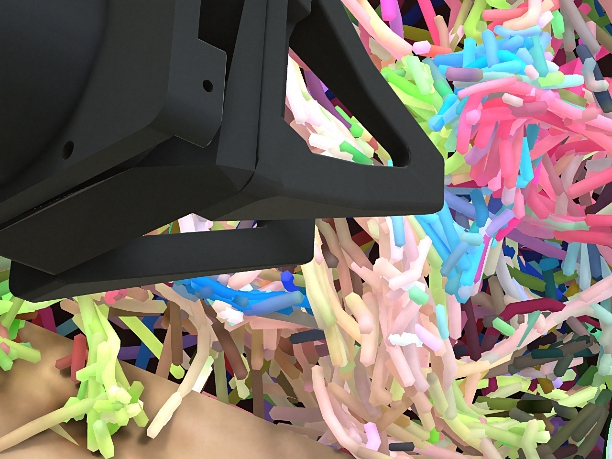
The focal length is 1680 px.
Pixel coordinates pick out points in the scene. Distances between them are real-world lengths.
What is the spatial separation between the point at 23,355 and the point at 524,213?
187 mm

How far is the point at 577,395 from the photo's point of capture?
0.647 meters

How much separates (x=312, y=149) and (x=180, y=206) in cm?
23.8

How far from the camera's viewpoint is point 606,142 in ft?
1.916

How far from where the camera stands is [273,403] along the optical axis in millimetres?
676

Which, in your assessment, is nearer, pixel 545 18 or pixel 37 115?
pixel 37 115

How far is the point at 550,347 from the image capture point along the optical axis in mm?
651

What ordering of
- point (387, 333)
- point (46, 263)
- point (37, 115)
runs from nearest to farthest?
point (37, 115) → point (46, 263) → point (387, 333)

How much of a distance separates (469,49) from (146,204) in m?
0.282

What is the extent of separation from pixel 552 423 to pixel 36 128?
0.366m

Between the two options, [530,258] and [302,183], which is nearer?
[302,183]

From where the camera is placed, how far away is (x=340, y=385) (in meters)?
0.597

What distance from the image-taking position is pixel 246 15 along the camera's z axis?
33.3 cm

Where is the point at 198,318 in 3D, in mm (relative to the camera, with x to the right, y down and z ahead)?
(-40, 33, 628)

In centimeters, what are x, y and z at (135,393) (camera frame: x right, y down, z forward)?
(-6.1, 5.9, 60.0)

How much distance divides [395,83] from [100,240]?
0.857 ft

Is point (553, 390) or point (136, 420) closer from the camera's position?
point (136, 420)

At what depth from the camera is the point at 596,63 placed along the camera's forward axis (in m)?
0.605

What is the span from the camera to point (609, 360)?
645 millimetres

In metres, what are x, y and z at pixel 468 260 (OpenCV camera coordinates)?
(0.057, 0.011, 0.583)

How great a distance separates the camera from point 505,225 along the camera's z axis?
0.602m

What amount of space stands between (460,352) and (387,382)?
0.044 metres

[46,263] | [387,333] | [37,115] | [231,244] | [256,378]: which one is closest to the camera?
[37,115]
